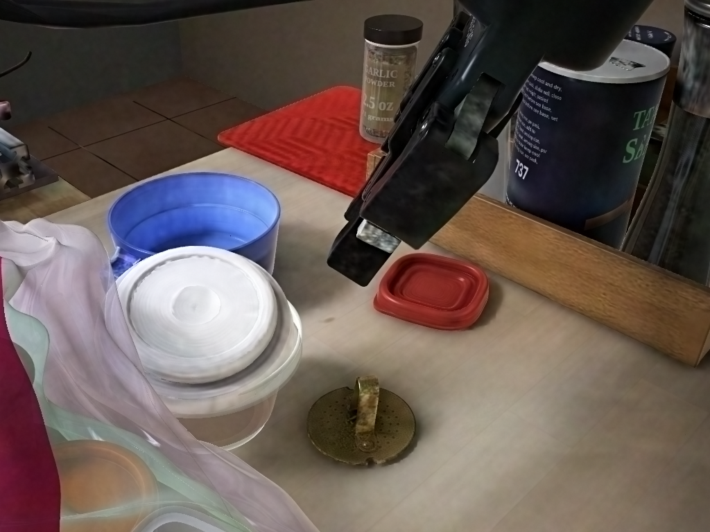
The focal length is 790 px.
<question>Given 0.7 meters, is the surface at <516, 411> nearer the camera than that?
(1) No
(2) Yes</question>
<answer>2</answer>
<question>camera to the perforated disc near <371, 409> distance pls
(1) 0.09 meters
(2) 0.20 meters
(3) 0.41 meters</question>
<answer>3</answer>
<question>Estimate how far the surface at <537, 498> lies from the small red lid near <428, 284> in the physical scene.
(1) 0.34 meters
(2) 0.67 meters
(3) 1.30 meters
(4) 0.18 meters</question>
<answer>4</answer>
<question>How far does the wooden organizer box near <548, 252> lie from the point of view of this shot?
(1) 1.97 meters
(2) 0.51 meters
(3) 1.00 meters</question>
<answer>2</answer>
<question>Which is the more faraway one, the surface at <317, 359> or the surface at <371, 204>?
(1) the surface at <371, 204>
(2) the surface at <317, 359></question>
<answer>2</answer>
<question>Need depth of the surface at <671, 74> from the camera.
(1) 1.26 meters
(2) 2.08 meters
(3) 0.77 meters</question>
<answer>3</answer>
<question>Could you tell me how far apart the surface at <430, 154> and the wooden organizer box near <548, 252> really are?
(1) 0.27 meters
(2) 0.40 meters
(3) 0.59 meters</question>
<answer>1</answer>
<question>Compute the depth of the small red lid near <428, 284> in camera coordinates.
(1) 0.93 meters
(2) 0.53 meters</question>
<answer>2</answer>
